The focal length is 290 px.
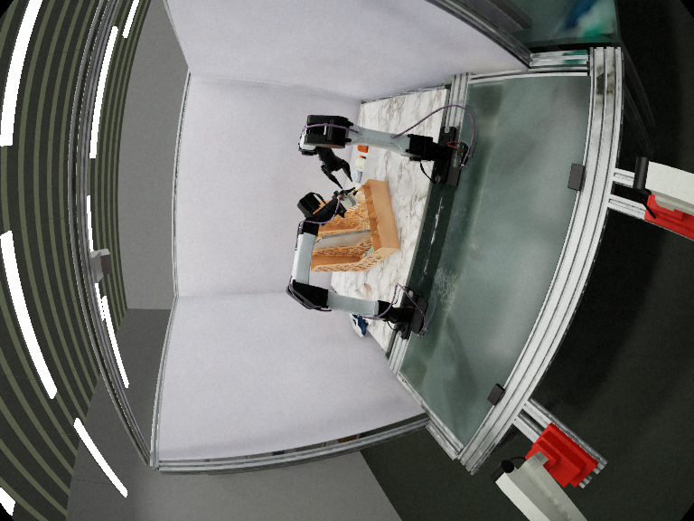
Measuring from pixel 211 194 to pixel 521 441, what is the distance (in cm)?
221.6

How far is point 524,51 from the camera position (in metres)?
0.557

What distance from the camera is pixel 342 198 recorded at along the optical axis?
37.58 inches

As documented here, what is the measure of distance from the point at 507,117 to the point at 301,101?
1.078m

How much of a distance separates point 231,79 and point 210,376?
4.501 feet

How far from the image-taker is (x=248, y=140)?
1.346 metres

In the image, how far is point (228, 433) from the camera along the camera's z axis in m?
0.764

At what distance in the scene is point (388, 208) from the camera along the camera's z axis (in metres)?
1.213

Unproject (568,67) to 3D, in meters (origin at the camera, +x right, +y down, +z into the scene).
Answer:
(0.555, -0.483, 0.464)

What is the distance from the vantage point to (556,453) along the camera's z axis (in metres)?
0.442

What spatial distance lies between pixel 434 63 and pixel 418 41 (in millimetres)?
167

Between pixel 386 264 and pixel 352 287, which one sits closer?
pixel 386 264

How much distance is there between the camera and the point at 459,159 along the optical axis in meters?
0.891

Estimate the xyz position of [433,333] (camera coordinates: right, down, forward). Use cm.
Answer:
(30.3, 25.5, 97.1)

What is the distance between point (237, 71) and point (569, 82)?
127.5 cm

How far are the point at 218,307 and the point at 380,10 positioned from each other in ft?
4.876

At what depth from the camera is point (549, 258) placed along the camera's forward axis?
0.586 metres

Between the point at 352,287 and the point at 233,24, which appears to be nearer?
the point at 233,24

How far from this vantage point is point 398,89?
1.167 meters

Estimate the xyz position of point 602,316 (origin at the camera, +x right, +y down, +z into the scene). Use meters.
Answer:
(1.173, 0.255, 0.960)

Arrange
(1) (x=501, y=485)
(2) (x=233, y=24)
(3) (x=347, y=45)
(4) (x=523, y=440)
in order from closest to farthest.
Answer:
1. (1) (x=501, y=485)
2. (2) (x=233, y=24)
3. (3) (x=347, y=45)
4. (4) (x=523, y=440)

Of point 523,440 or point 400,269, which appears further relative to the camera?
point 523,440

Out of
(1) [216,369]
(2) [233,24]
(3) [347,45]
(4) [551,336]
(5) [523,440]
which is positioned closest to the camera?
(4) [551,336]
